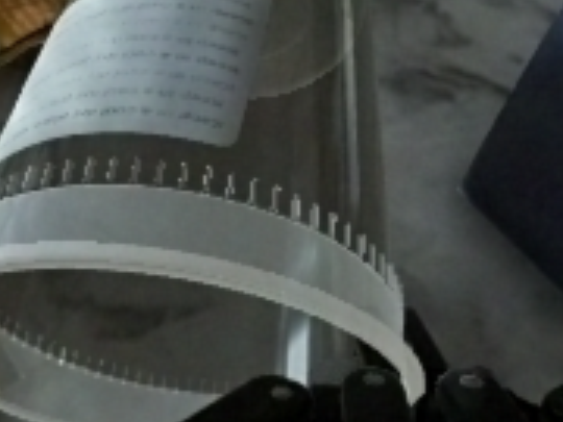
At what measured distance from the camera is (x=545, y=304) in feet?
0.719

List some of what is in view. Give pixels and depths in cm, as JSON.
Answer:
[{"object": "clear cup", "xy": [173, 229], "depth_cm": 10.5}]

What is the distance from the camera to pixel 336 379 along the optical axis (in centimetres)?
13.1

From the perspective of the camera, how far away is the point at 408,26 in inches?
10.91

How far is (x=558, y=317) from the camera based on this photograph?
21.7 cm

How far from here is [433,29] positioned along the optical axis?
0.277 metres

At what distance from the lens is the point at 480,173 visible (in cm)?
22.4
